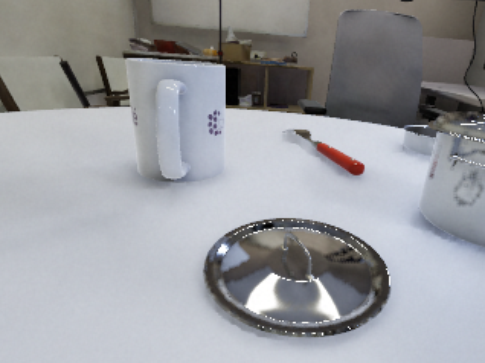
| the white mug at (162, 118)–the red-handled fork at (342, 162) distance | 187 millimeters |
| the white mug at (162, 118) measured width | 76 millimeters |
